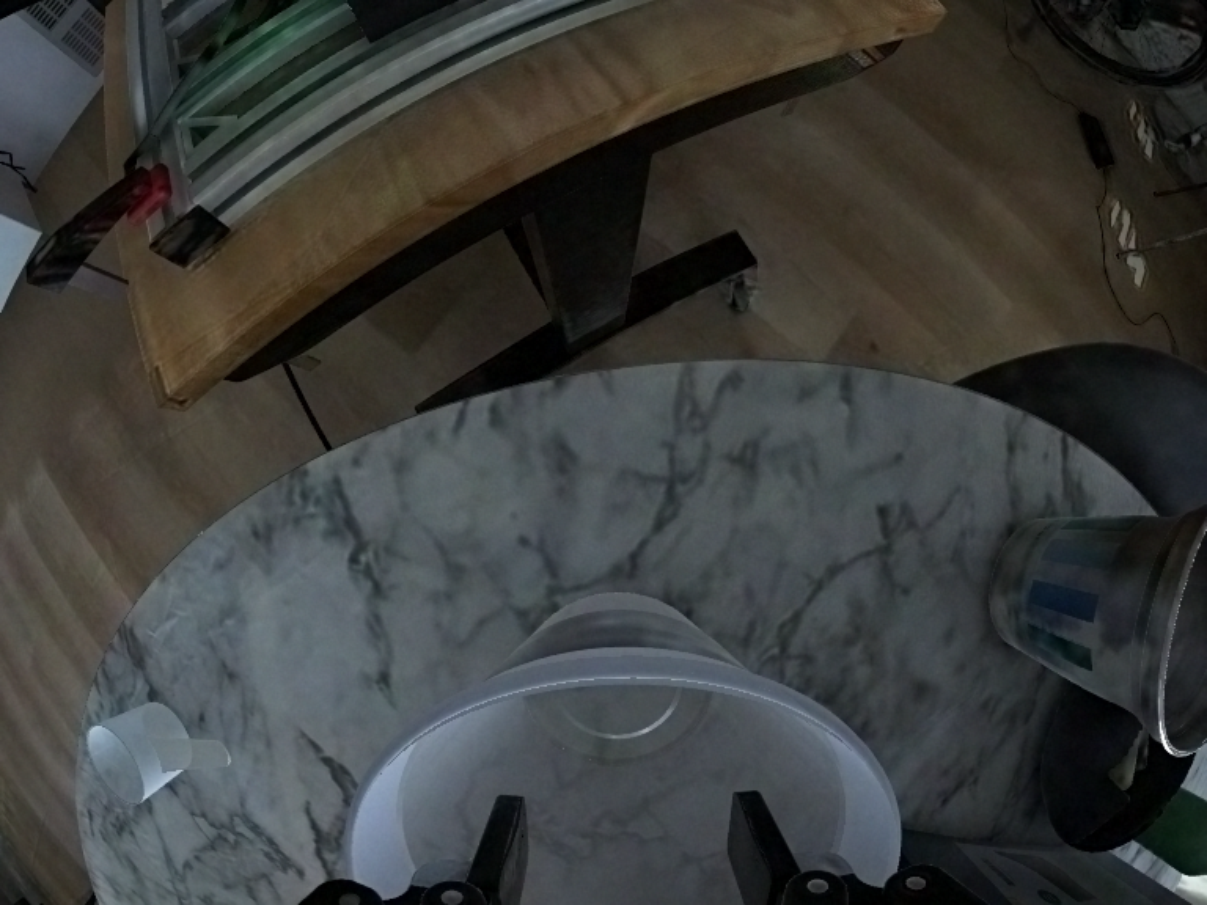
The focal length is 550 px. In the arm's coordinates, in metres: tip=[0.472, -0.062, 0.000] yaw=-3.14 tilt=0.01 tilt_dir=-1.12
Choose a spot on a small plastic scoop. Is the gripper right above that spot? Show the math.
Small plastic scoop: pixel (143, 748)
Where the gripper would land: (618, 687)
Offset right in the picture ≈ -0.239 m
Offset up in the picture ≈ -0.053 m
Picture right, in the arm's axes = (cos(yaw), sin(yaw)) = (cos(-3.14), sin(-3.14)) = (-1.000, -0.002)
Picture up, in the arm's axes = (-sin(yaw), cos(yaw)) = (0.002, -1.000)
Move = offset right × picture right + offset up × picture up = -0.239 × (-1.000, -0.002) + (-0.053) × (0.002, -1.000) = (0.239, 0.053) m
Goal = tip + move = (0.472, -0.062) + (0.239, 0.053) = (0.711, -0.009) m
Length of the move = √(0.239² + 0.053²) = 0.245 m
Lined up (within 0.02 m)? 0.245 ≥ 0.02, so no
